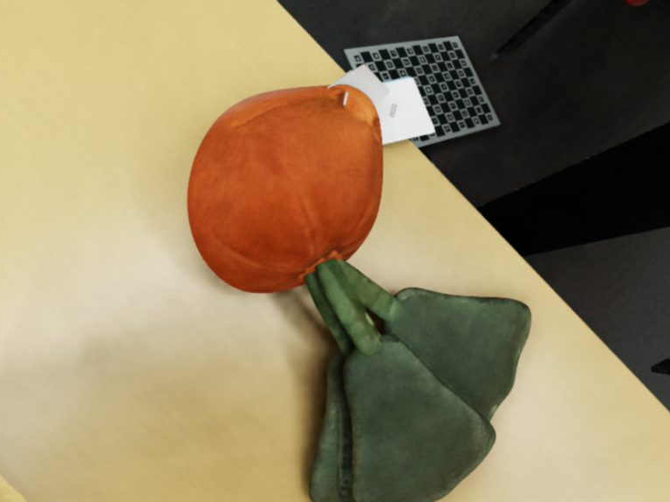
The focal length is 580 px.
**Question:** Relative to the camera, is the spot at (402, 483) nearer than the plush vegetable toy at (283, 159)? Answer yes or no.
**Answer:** No.

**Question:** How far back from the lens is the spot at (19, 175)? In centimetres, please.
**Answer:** Roughly 25.2cm.

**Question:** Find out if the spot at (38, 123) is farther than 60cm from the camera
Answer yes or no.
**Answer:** No.

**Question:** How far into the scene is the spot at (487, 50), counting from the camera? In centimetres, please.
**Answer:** Roughly 113.3cm.

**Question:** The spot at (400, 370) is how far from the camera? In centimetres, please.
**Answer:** Roughly 23.5cm.

